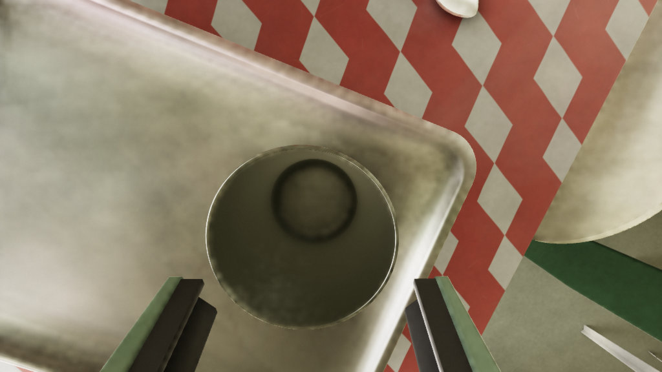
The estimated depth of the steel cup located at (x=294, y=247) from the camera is 5.8 inches.
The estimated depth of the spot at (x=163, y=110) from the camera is 6.1 inches.
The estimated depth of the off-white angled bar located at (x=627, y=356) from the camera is 37.2 inches.
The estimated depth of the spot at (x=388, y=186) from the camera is 6.4 inches.
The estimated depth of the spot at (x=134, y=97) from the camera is 6.0 inches.
